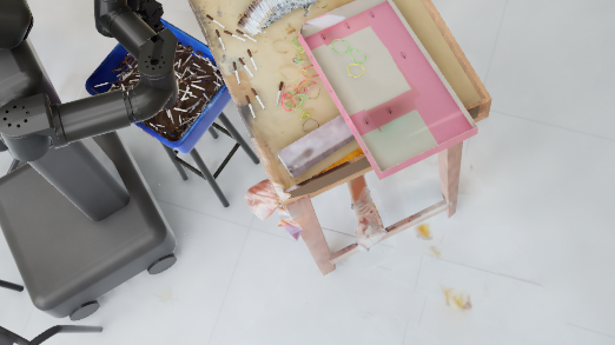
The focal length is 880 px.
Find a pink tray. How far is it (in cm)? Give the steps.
Position in the image: (378, 111)
Opposite edges: (338, 108), (429, 55)
Span in pixels = √((429 - 338)² + (108 - 55)²) = 105 px
Real span ≈ 25.8 cm
Depth = focal length × real span / span in pixels = 880 × 25.8 / 105 = 216.2 cm
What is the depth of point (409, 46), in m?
2.12
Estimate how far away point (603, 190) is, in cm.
271.9
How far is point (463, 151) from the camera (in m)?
2.84
